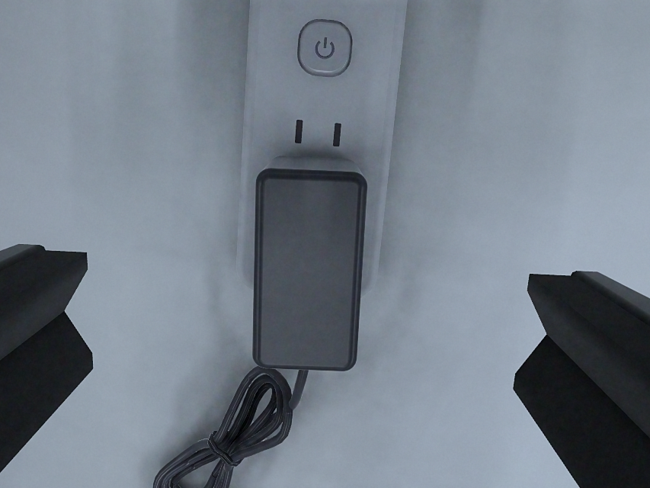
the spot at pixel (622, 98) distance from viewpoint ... 21.3 centimetres
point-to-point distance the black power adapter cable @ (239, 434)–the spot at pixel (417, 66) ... 16.3 centimetres
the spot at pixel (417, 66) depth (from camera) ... 21.0 centimetres
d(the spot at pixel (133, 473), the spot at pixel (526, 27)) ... 24.7 centimetres
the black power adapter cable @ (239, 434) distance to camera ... 22.8 centimetres
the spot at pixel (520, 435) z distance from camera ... 24.3 centimetres
